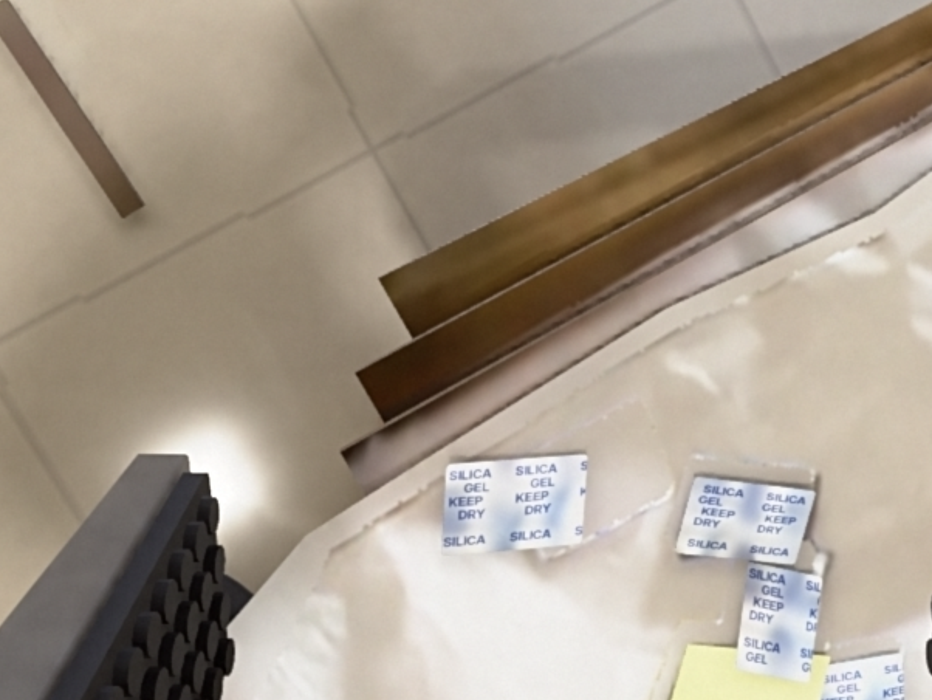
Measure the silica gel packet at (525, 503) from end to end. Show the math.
Real span ≈ 4.4 cm
Edges: (444, 510), (585, 499)
Span in the image = √((585 − 444)² + (510 − 499)²) = 141 px
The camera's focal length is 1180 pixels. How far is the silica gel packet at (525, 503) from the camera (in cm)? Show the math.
Distance = focal length × real span / span in the image = 1180 × 4.4 / 141 = 36.8 cm
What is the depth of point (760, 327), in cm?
38.2
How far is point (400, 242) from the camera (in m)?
0.875
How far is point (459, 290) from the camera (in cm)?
38.5
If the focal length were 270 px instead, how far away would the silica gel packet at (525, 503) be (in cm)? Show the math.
Distance = focal length × real span / span in the image = 270 × 4.4 / 141 = 8.4 cm
